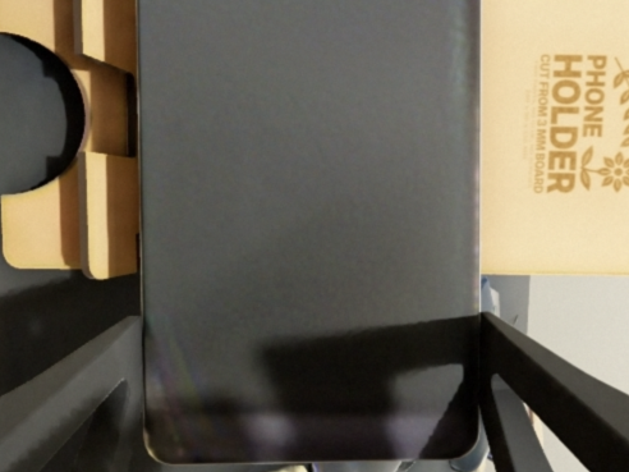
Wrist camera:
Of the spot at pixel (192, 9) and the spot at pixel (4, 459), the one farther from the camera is the spot at pixel (192, 9).
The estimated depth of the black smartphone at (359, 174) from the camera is 10.9 cm.
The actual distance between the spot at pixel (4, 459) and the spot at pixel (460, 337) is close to 9.0 cm.
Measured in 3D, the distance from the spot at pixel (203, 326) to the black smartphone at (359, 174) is 5.0 cm.
